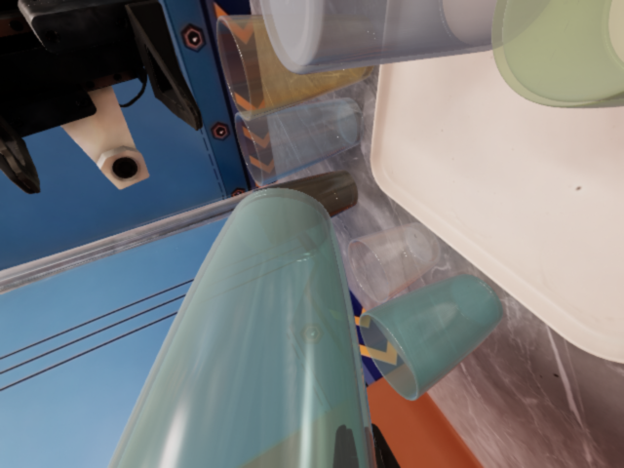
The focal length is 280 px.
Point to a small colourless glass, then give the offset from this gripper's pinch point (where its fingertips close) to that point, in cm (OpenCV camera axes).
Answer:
(391, 267), offset (5.9, -4.1, 17.0)

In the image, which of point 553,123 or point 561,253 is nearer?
point 553,123

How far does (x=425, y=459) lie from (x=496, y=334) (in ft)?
0.91

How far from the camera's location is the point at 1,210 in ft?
1.94

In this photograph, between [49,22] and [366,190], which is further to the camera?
[366,190]

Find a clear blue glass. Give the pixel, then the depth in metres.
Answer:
(302, 130), 0.306 metres

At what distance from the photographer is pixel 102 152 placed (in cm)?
24.9

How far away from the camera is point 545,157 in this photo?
0.18 meters

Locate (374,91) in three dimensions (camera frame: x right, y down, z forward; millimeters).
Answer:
(69, -156, 308)

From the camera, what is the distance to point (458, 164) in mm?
242

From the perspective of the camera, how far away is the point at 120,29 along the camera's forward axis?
7.34 inches

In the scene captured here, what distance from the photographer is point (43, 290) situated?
667mm

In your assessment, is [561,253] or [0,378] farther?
[0,378]

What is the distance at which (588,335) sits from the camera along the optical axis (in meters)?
0.19

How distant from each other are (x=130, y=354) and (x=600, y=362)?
2.240 ft

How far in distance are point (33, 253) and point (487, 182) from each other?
0.93 m

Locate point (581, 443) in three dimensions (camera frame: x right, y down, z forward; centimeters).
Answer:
(22.7, 17.6, 23.8)

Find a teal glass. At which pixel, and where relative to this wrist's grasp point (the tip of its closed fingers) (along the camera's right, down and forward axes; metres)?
(431, 333), offset (0.078, 0.006, 0.124)

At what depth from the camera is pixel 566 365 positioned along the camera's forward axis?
22.5 centimetres

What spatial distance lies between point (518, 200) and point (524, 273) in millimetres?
61
